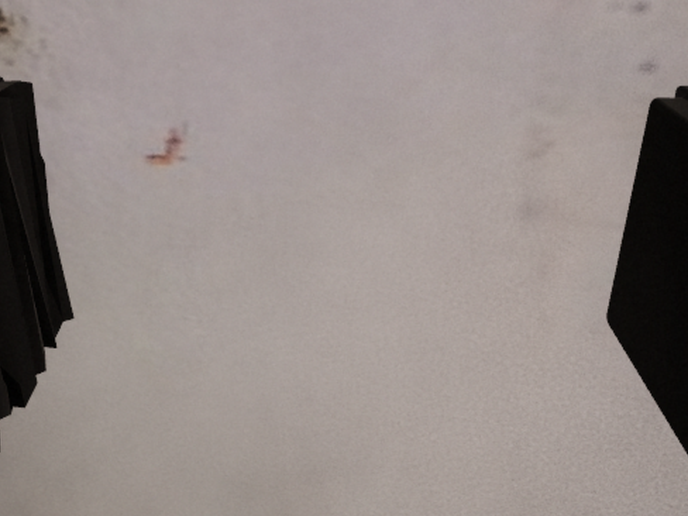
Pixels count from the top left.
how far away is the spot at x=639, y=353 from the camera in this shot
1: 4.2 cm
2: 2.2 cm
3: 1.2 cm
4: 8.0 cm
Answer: 4
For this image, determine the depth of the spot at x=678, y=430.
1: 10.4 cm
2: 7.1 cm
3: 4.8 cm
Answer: 2
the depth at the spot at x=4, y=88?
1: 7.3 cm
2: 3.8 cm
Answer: 1
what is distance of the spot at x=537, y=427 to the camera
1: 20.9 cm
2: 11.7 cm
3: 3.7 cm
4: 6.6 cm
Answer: 1
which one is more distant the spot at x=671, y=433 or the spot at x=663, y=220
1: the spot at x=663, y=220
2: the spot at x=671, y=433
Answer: 2
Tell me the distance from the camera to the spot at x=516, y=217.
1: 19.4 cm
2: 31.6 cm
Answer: 1
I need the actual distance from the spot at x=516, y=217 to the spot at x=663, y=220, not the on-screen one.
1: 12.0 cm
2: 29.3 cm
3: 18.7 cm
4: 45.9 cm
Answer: 1
